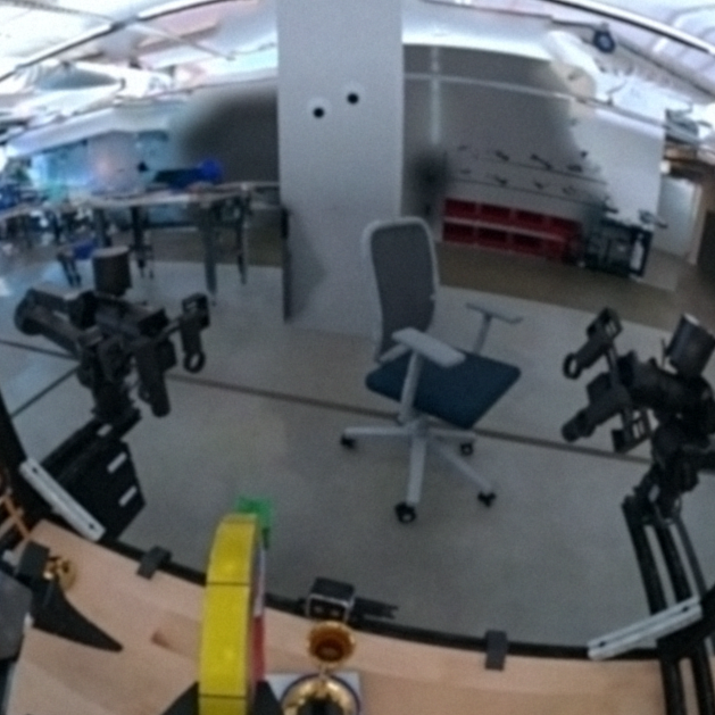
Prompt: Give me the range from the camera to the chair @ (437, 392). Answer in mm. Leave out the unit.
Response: 1517

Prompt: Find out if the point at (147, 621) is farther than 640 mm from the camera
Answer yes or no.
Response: no

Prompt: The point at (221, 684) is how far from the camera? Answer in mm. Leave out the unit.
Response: 82

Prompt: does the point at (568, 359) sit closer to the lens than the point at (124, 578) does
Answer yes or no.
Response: no

